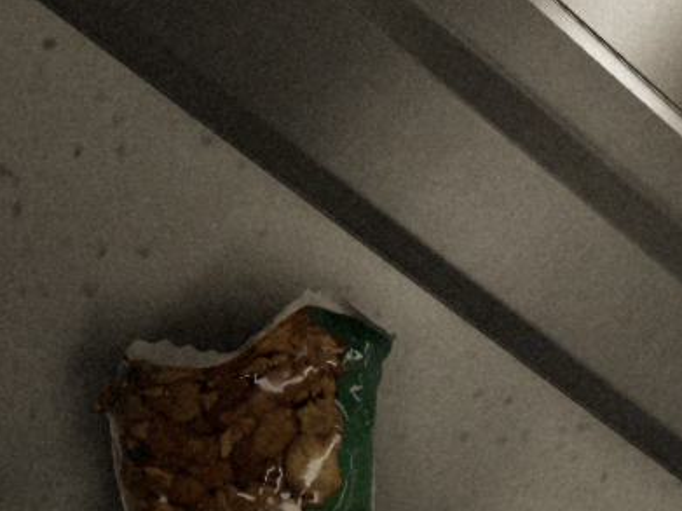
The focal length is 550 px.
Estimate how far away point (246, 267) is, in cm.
10.0
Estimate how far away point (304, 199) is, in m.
0.10
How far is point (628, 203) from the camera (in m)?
0.10
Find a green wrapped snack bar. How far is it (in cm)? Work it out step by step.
Position in the image: (295, 483)
Endpoints: (120, 490), (375, 490)
Size in pixels = 375 − 120 = 255 px
Real size ≈ 3.8 cm
Distance from the camera = focal length × real size ÷ size in pixels = 550 × 3.8 ÷ 255 = 8.2 cm
